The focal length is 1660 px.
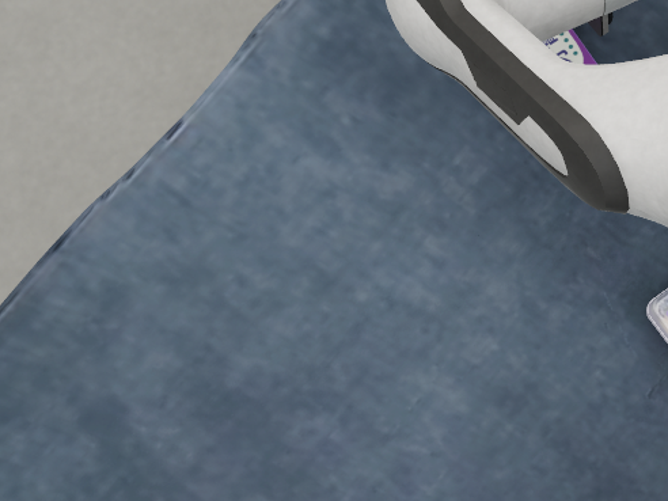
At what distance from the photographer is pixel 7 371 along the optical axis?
1.275m

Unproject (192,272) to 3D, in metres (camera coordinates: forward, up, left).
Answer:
(1.286, -0.017, 0.110)

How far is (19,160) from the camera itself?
6.821ft

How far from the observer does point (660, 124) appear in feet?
2.583

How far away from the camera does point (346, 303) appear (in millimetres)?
1278

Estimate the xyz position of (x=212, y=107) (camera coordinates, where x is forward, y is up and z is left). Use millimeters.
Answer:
(1313, 113, 96)

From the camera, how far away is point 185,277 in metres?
1.286

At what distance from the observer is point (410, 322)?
1.273 metres

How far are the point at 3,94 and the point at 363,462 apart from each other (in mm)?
1017

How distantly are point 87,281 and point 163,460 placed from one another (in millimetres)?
151

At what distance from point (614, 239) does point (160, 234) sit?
1.156 feet

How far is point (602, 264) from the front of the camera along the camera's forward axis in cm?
127.8

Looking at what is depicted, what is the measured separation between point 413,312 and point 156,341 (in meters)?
0.198

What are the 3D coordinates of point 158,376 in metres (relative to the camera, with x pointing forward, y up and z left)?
(1.271, -0.096, 0.134)

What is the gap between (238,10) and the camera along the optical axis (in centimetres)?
211.1

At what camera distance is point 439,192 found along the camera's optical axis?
50.92 inches

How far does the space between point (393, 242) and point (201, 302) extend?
0.155m
